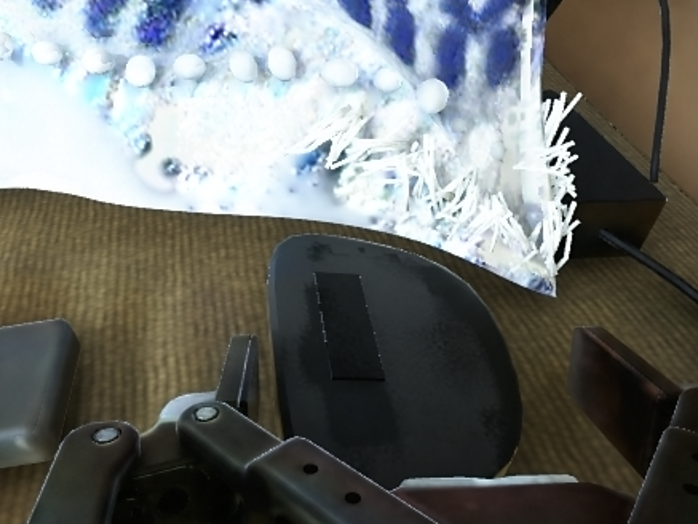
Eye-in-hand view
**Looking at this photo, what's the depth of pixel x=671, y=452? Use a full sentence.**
From the lens, pixel x=671, y=452 is about 0.098 m away.

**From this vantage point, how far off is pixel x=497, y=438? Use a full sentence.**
The z-distance from the camera to pixel x=497, y=438 is 0.151 m.

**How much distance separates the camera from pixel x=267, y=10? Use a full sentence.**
Pixel x=267, y=10 appears at a camera distance of 0.191 m.

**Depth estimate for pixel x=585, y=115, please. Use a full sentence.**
Seen from the camera, pixel x=585, y=115 lies at a depth of 0.360 m.

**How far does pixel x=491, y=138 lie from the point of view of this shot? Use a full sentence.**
The camera sees pixel x=491, y=138 at a depth of 0.223 m.

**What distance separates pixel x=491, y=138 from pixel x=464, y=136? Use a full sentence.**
Measured in 3D, the distance from pixel x=491, y=138 to pixel x=464, y=136 is 0.012 m.

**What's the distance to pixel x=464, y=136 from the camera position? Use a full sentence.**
Pixel x=464, y=136 appears at a camera distance of 0.218 m.

